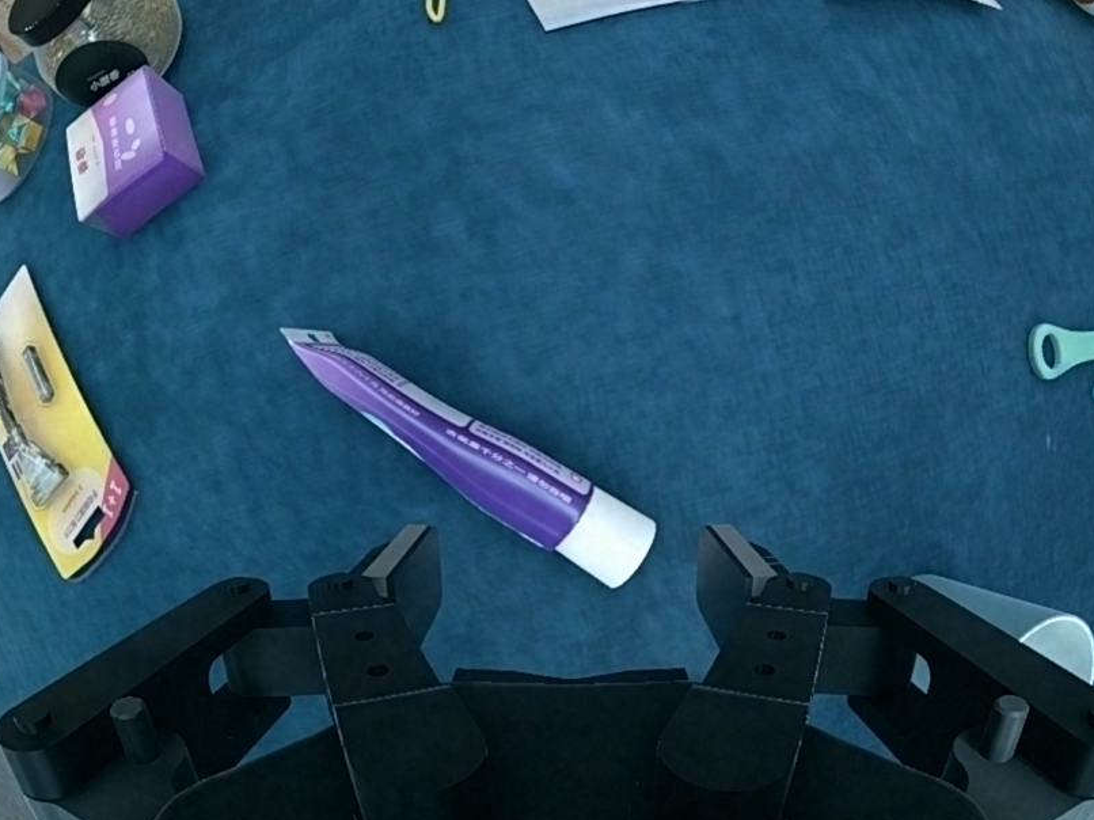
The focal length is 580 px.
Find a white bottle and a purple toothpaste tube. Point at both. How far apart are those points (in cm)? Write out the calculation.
White bottle: at (1079, 0), depth ≈ 24.2 cm
Purple toothpaste tube: at (464, 448), depth ≈ 21.7 cm
Offset across the image ≈ 55.6 cm
Depth offset = 24.2 - 21.7 = 2.5 cm
Total distance = √(offset across the image² + depth offset²) = √(55.6² + 2.5²) = 55.7 cm
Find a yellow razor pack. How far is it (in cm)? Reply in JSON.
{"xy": [41, 387], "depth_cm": 23.6}
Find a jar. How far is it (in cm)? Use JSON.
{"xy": [139, 0], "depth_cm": 19.3}
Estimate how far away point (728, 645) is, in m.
0.065
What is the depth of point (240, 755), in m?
0.073
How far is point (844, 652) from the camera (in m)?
0.086
